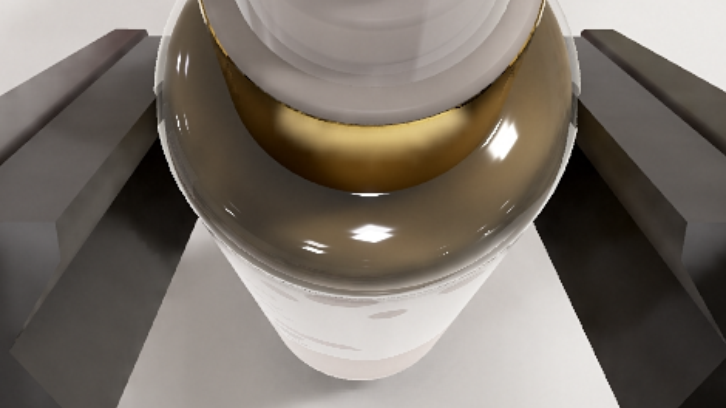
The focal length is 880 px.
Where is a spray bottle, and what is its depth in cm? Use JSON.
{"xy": [255, 133], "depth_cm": 7.6}
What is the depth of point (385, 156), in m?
0.068
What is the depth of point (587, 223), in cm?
8.9
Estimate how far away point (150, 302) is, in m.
0.082
